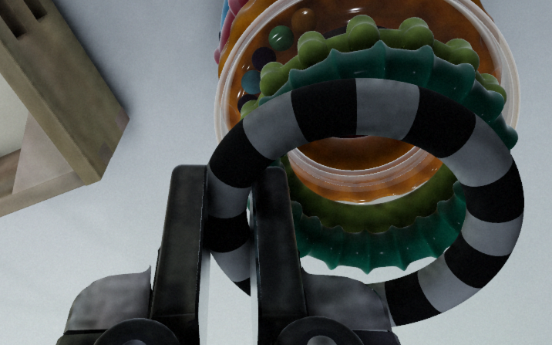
Need the closer of pixel x=511, y=258 and pixel x=257, y=123 to the camera.
Answer: Pixel x=257, y=123
How far does pixel x=92, y=42 lie from the point of view of this shot? Spell it out.
Answer: Two hundred thirty-nine millimetres
Would you say pixel x=417, y=200 lies more than 70 millimetres from where the camera is?
Answer: Yep
I'm checking: pixel x=270, y=306 further than 170 millimetres from the camera?
Answer: Nope
Determine the distance from pixel x=270, y=306 to pixel x=427, y=140. Spell it out.
Answer: Thirty-seven millimetres
Give an estimate of the distance between pixel x=511, y=258 and pixel x=92, y=42. Spell it out.
Answer: Two hundred forty-eight millimetres
How far is pixel x=427, y=140 from me, looking through this camera? Spell it out.
Answer: Ninety millimetres
depth of pixel x=348, y=113
Spell it out.
Answer: Eighty-eight millimetres
